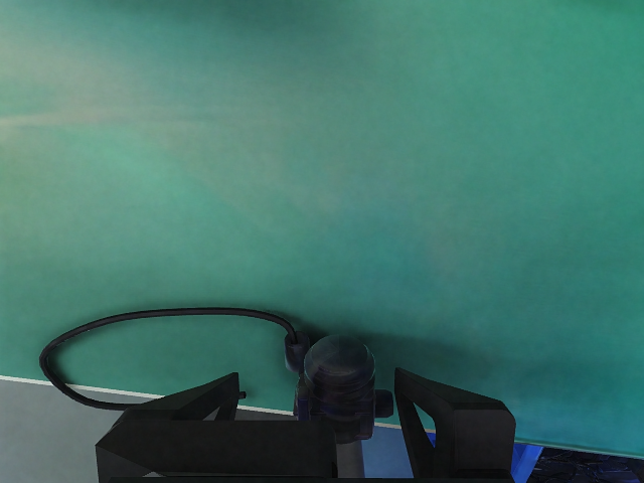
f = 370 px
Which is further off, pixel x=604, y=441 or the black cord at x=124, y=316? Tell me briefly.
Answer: Depth comparison of pixel x=604, y=441 and the black cord at x=124, y=316: the farther is pixel x=604, y=441.
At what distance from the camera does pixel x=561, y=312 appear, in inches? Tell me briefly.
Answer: Pixel x=561, y=312 has a depth from the camera of 7.9 in.
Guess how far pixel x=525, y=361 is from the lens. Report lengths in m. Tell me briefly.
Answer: In this image, the depth of pixel x=525, y=361 is roughly 0.214 m.
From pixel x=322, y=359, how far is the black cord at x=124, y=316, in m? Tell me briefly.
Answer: Taking depth into account, pixel x=322, y=359 and the black cord at x=124, y=316 are 0.111 m apart.
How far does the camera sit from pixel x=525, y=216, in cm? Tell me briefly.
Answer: Pixel x=525, y=216 appears at a camera distance of 18.0 cm.
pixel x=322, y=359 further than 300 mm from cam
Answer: Nope.
